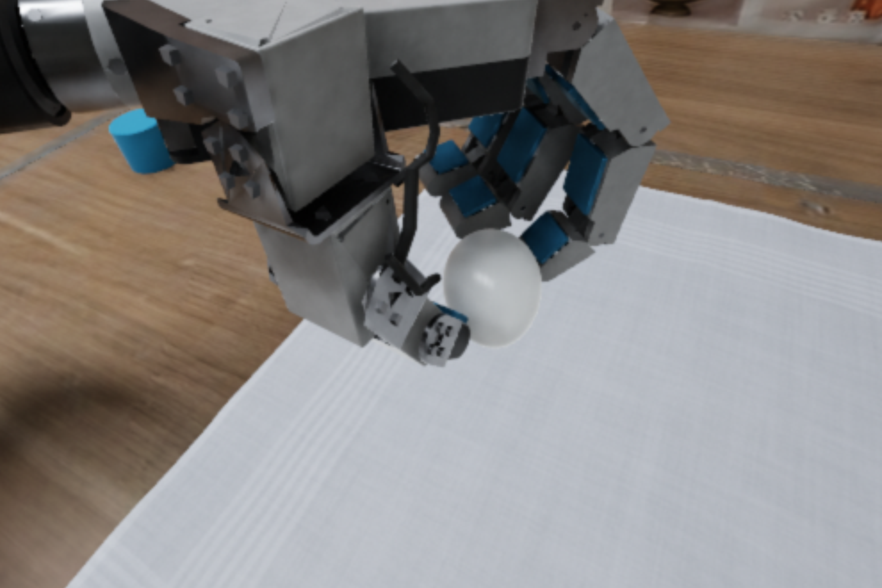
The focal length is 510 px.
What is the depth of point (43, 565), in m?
0.209
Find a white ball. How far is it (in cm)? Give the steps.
Position in the image: (508, 305)
Opposite edges: (461, 240), (526, 331)
Apparent size = sqrt((526 - 461)**2 + (331 - 240)**2) = 112 px
Real size ~ 5.0 cm
Distance from the camera = focal length * real size / apparent size = 510 * 5.0 / 112 = 22.8 cm
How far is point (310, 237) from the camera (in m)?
0.116
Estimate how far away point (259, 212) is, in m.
0.120
